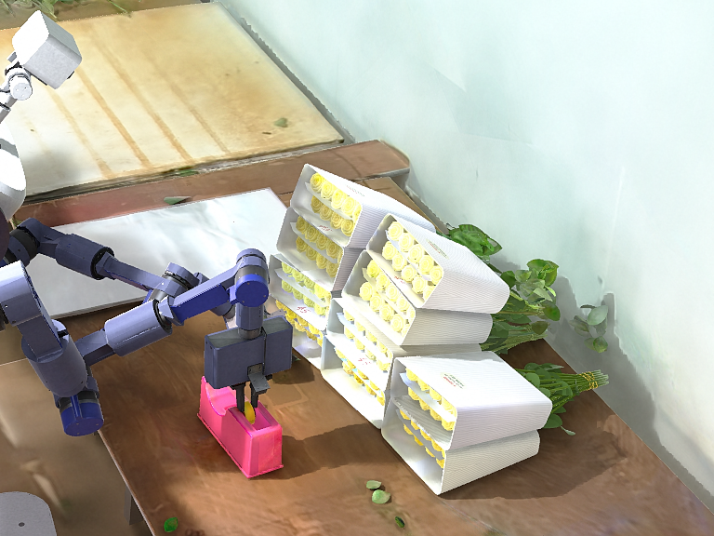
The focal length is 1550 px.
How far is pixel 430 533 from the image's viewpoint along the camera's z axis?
2.596 metres

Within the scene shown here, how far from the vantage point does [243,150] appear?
3.685 m

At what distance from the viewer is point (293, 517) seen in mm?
2605

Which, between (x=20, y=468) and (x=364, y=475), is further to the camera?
(x=20, y=468)

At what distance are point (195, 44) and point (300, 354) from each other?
1402 millimetres

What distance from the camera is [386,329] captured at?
2779 mm

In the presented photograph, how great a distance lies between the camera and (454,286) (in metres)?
2.721

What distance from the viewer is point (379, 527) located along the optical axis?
8.532 ft

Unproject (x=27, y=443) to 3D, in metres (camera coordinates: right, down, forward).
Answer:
(-0.831, 0.442, 3.917)

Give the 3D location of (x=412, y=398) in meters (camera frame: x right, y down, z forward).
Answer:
(0.099, 0.233, 2.768)

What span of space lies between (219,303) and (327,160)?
1.200 m

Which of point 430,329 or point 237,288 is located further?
point 430,329

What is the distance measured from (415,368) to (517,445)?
22.6 centimetres

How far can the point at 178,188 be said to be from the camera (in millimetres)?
3519

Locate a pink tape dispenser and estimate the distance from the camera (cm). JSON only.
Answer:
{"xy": [249, 452], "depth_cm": 265.2}

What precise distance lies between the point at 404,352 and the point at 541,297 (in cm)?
32.6

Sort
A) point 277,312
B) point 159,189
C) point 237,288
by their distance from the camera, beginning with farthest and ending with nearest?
point 159,189 → point 277,312 → point 237,288

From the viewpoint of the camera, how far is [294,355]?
293.6cm
